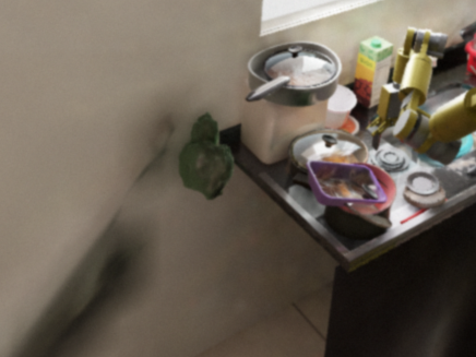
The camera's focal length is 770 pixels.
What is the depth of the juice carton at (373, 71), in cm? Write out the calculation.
True span ≈ 10.2 cm
Opposite edges: (356, 69), (388, 74)
Apparent span = √((388 - 356)² + (74 - 69)²) = 32 px
Depth = focal length × true span / apparent span = 770 × 10.2 / 32 = 245.4 cm
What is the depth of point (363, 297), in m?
1.995
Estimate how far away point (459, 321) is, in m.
2.403
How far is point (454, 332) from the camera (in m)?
2.420
